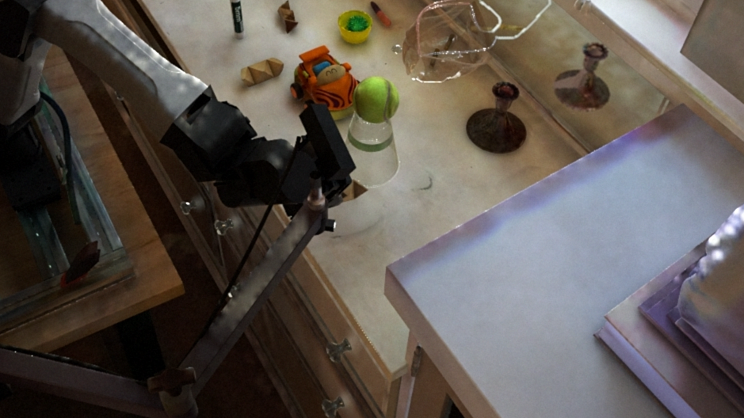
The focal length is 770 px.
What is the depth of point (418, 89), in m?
1.27
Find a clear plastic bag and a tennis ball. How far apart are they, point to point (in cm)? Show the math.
Clear plastic bag: at (438, 15), depth ≈ 129.2 cm
Tennis ball: at (371, 108), depth ≈ 102.1 cm
Offset in the image plane ≈ 19.7 cm
Depth offset = 129.2 - 102.1 = 27.1 cm
Straight-line distance = sqrt(offset in the image plane^2 + depth offset^2) = sqrt(19.7^2 + 27.1^2) = 33.5 cm
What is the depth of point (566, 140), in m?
1.21
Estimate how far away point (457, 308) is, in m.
0.76
